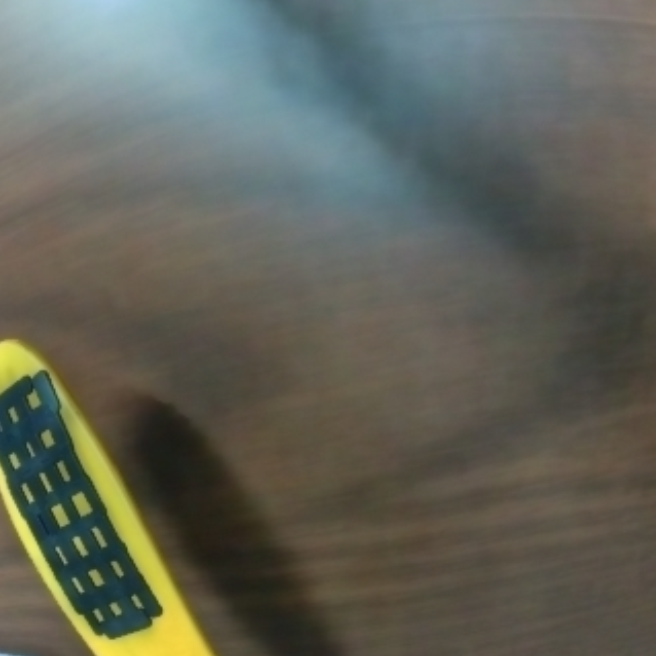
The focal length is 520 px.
### How far does pixel (x=173, y=260) lie from the point of view of this shot?
Roughly 10 cm from the viewpoint.

### Which of the two, pixel (x=251, y=620) or pixel (x=648, y=50), is further from the camera?
I'd go with pixel (x=251, y=620).

### In this picture, how far from the camera is pixel (x=402, y=186)?
9 cm.

